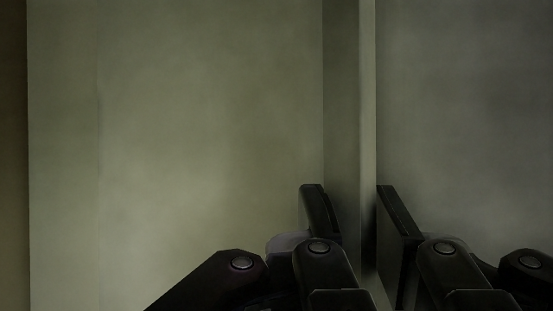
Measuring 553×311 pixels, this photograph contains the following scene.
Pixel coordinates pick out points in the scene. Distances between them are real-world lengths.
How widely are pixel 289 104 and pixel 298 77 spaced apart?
0.034ft

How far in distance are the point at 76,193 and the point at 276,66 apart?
1.388 feet

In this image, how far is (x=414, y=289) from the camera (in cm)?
13.3

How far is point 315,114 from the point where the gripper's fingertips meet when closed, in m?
0.041

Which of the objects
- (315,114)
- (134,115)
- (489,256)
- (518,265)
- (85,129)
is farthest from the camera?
(85,129)

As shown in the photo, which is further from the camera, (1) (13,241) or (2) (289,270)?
(1) (13,241)

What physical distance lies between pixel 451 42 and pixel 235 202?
100 mm

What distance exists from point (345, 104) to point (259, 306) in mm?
65

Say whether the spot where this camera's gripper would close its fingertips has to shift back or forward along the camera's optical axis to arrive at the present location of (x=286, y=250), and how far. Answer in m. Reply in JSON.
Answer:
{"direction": "back", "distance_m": 0.038}

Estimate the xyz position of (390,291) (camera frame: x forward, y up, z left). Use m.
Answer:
(0.147, -0.037, -0.031)

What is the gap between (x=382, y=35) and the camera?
0.183 metres

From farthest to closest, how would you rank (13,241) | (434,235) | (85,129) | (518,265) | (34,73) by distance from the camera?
(13,241)
(34,73)
(85,129)
(434,235)
(518,265)

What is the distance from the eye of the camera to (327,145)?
159 millimetres

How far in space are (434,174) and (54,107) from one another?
1.652 ft

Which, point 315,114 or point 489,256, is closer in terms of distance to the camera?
point 489,256

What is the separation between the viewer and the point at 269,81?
8.13 inches

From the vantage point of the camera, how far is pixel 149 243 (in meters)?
0.241

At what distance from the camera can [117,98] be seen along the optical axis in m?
0.250

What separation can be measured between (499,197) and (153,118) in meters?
0.145

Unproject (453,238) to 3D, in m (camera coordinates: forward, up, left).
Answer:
(0.144, -0.022, -0.047)

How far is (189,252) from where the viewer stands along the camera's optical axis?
229mm

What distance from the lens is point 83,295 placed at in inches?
22.14

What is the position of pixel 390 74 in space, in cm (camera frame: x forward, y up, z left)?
(18.1, 2.7, -3.8)

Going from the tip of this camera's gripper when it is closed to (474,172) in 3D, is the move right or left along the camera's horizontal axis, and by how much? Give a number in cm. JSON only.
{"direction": "right", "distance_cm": 4.0}

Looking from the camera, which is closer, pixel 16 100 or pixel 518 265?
pixel 518 265

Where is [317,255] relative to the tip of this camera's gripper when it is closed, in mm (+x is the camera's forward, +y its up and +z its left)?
(-51, -4, 12)

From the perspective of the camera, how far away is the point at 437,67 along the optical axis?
173 mm
